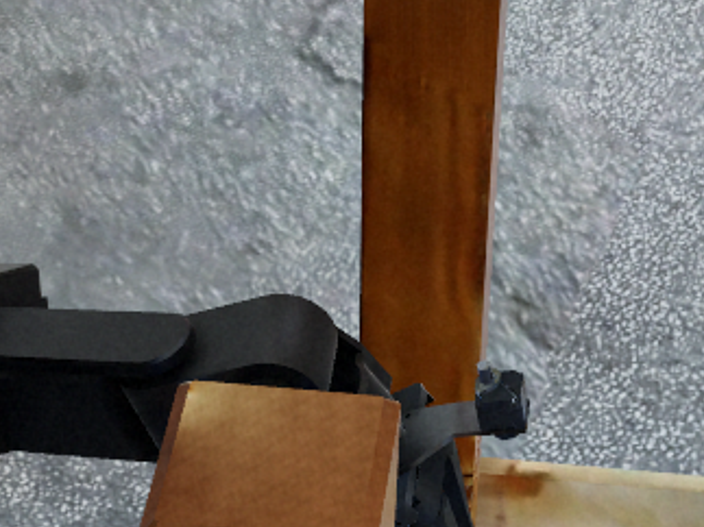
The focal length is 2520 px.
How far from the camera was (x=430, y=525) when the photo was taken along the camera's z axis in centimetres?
136.6

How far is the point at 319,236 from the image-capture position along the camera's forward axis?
2572mm

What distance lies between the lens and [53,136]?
2688 mm

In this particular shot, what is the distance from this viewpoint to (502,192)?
263.4 centimetres

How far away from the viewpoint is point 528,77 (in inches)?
109.95

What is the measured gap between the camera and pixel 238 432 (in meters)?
0.78

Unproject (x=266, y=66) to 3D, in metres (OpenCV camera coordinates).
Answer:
(-0.094, -0.217, 2.794)

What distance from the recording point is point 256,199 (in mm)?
2615

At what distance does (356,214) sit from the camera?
2600mm

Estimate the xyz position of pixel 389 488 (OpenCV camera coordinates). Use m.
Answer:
(0.011, 0.070, 0.778)

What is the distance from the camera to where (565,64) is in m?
2.81

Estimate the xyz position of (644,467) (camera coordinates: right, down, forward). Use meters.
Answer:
(0.271, 0.189, 2.337)
